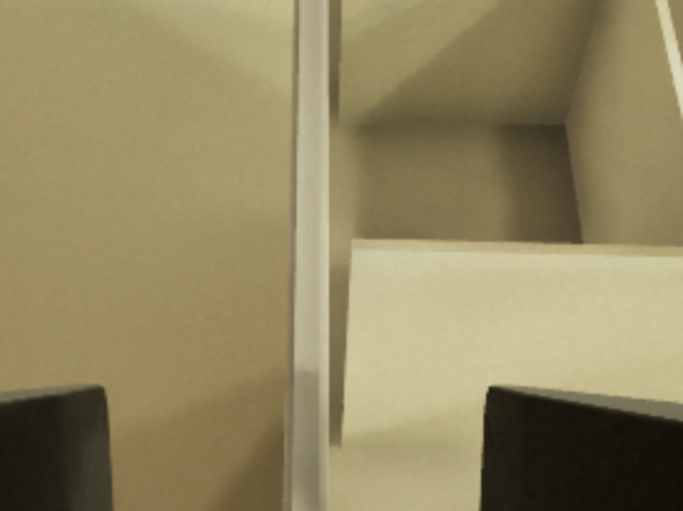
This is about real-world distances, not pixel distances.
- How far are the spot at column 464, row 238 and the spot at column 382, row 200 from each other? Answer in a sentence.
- It's about 16 millimetres.
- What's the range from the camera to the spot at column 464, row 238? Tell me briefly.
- Roughly 197 millimetres from the viewpoint.
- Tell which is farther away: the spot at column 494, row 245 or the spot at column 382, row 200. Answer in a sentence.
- I'd go with the spot at column 382, row 200.
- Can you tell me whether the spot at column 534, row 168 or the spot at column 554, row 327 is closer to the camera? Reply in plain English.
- The spot at column 554, row 327, by the look of it.
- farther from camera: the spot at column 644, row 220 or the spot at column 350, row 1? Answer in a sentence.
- The more distant is the spot at column 350, row 1.
